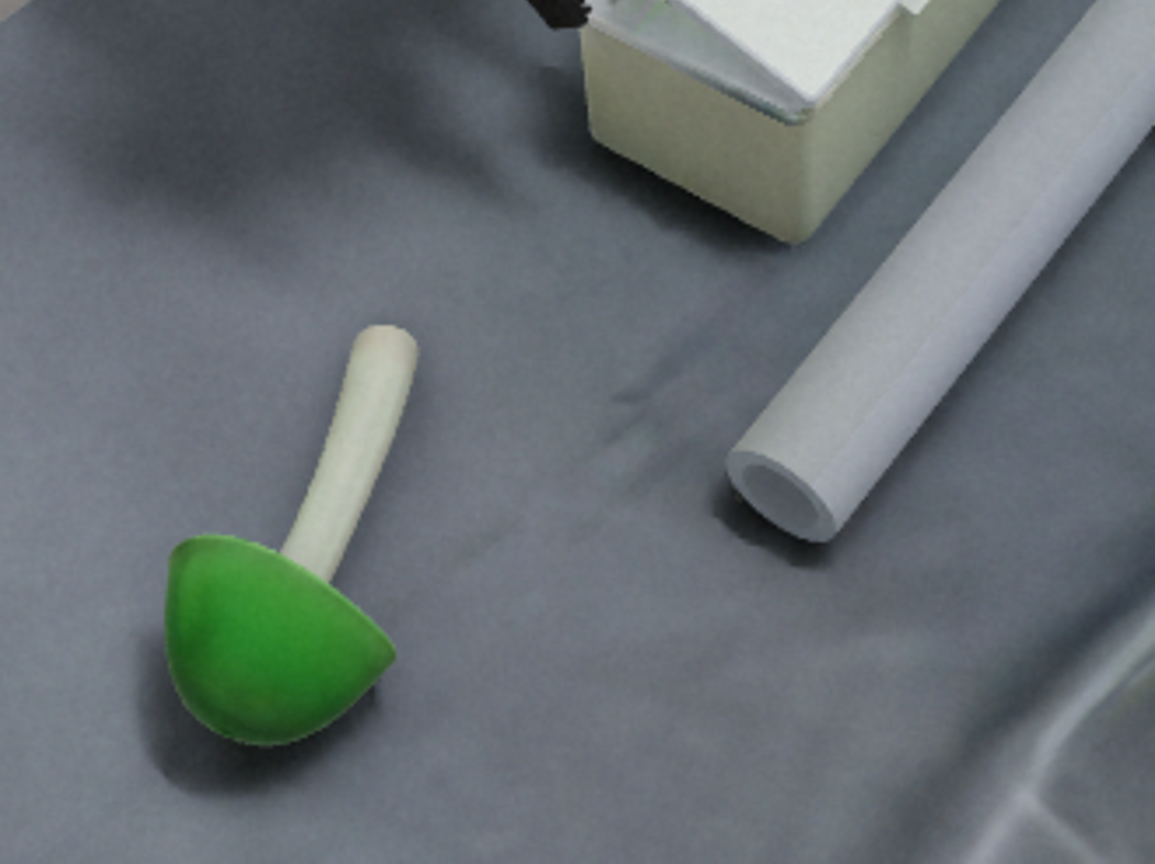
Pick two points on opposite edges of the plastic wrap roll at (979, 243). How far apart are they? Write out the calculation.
Real size ≈ 3.9 cm
Opposite edges: (931, 204), (1028, 283)
Size in the image = √((1028 − 931)² + (283 − 204)²) = 125 px
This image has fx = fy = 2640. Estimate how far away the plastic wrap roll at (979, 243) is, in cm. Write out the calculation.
Distance from the camera = focal length × real size ÷ size in the image = 2640 × 3.9 ÷ 125 = 82.4 cm
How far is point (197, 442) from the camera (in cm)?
87.3
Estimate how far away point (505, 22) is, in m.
0.956
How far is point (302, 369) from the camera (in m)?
0.883
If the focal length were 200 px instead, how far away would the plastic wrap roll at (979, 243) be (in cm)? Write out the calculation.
Distance from the camera = focal length × real size ÷ size in the image = 200 × 3.9 ÷ 125 = 6.2 cm
